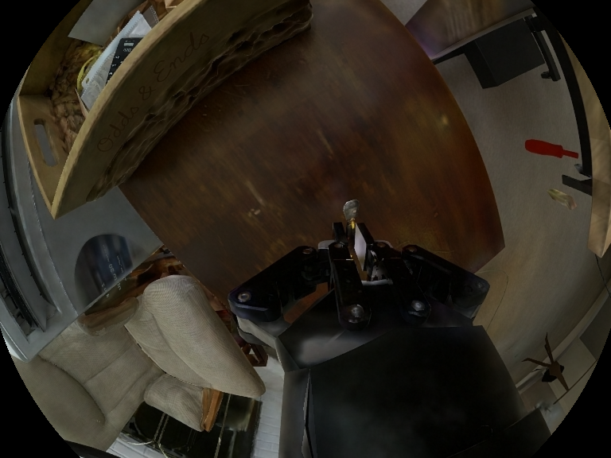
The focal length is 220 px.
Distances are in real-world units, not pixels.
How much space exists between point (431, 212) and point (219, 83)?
270mm

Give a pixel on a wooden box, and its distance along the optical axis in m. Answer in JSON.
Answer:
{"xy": [192, 47], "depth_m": 0.094}

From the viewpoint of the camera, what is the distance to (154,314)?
467mm

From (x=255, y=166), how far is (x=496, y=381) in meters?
0.229

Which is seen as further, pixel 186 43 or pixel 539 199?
pixel 539 199

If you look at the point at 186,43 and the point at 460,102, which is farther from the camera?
the point at 460,102

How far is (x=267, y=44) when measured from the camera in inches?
5.94

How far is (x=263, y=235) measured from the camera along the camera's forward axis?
24.4cm

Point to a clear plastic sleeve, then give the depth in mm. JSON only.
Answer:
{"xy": [92, 98], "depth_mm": 129}

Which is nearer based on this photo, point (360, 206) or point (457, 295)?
point (457, 295)

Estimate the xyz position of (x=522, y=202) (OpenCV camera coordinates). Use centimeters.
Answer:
(113.6, -14.0, 75.6)

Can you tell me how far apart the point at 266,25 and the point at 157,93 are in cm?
9.8

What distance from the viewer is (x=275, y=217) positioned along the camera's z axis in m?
0.235

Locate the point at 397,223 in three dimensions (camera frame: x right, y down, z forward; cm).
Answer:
(10.3, -0.7, 23.4)

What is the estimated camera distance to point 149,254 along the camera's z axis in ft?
1.594

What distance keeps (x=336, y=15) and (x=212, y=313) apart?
607mm

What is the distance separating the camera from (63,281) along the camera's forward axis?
21.7 centimetres

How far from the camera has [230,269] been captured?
0.263m

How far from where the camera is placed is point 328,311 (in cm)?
8.4
